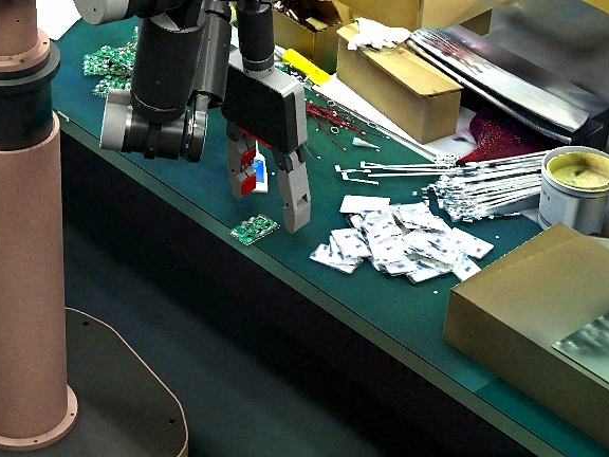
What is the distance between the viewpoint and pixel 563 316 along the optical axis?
2332mm

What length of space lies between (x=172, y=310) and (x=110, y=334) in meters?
0.47

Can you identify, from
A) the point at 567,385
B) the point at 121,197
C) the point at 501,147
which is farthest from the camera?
the point at 121,197

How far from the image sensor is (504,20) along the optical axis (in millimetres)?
3178

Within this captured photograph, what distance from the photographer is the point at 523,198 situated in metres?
2.67

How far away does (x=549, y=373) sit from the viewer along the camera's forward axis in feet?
7.51

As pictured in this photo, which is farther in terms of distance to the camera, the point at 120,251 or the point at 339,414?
the point at 120,251

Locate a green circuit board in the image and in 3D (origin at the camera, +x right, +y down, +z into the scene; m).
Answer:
[254,231], at (-0.077, 0.004, 2.596)

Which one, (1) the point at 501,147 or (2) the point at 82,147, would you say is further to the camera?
(2) the point at 82,147

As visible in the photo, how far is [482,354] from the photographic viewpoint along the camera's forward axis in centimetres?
237.2

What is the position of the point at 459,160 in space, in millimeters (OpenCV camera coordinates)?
(253, -111, 2757)

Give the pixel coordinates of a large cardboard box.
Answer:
(537, 275)

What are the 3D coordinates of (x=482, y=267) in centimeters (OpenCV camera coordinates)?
(27.0, 5.9, 256.5)

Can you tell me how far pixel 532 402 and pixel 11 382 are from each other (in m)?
0.91

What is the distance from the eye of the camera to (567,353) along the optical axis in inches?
89.12

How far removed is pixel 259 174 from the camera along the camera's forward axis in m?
2.70

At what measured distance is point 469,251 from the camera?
258.8cm

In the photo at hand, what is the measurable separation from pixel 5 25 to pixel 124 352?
83.9 cm

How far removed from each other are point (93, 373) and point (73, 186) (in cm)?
97.4
